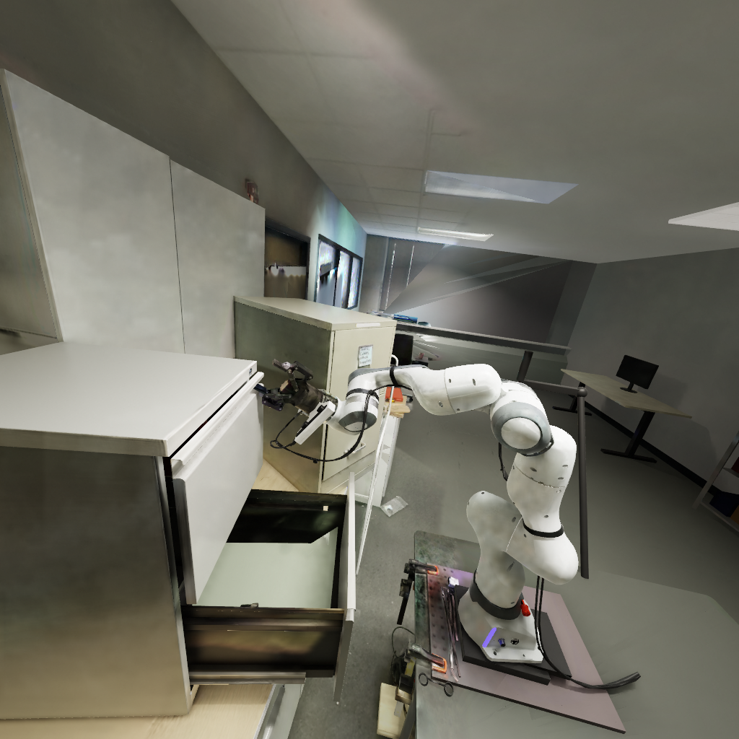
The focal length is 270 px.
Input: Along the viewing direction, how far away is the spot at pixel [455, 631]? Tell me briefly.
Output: 78.6 cm or so.
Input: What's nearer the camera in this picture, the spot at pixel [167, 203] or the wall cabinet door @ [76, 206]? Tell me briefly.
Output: The wall cabinet door @ [76, 206] is closer.
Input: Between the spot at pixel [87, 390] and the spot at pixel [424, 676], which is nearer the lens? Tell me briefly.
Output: The spot at pixel [87, 390] is the nearer one.
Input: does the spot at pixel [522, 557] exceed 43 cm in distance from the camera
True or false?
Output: True.
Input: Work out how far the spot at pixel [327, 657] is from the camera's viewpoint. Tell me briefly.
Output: The spot at pixel [327, 657] sits about 60.3 cm away.
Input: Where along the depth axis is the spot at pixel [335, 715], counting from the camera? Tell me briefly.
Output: Close to 119.1 cm.
